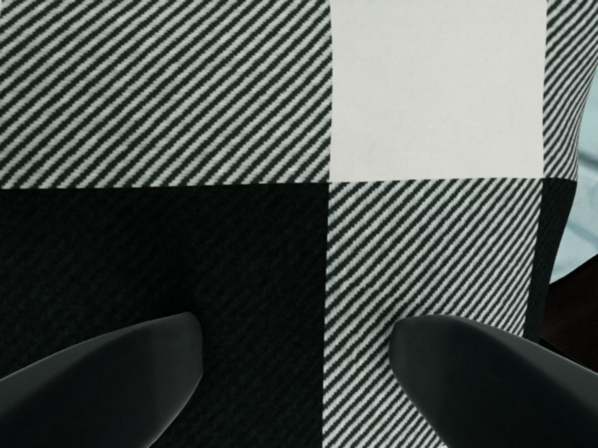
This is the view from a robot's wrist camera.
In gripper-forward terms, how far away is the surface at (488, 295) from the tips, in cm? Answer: 0.7 cm
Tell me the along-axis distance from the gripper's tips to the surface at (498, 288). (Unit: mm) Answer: 9 mm
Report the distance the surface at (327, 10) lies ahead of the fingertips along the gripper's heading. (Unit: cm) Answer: 0.7 cm
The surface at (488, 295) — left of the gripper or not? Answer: no
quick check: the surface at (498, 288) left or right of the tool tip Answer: right
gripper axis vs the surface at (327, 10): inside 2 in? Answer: no
